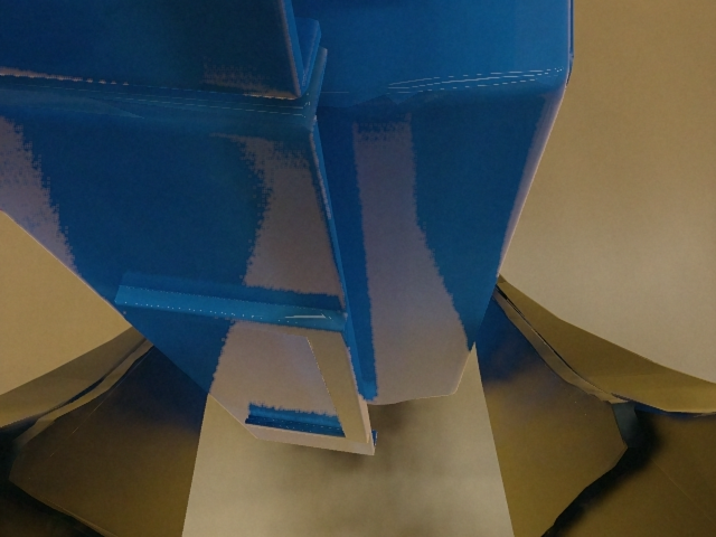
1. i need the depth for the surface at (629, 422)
6.6 centimeters
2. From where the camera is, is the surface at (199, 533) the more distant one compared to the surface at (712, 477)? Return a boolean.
true
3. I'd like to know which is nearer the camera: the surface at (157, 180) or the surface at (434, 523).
the surface at (157, 180)
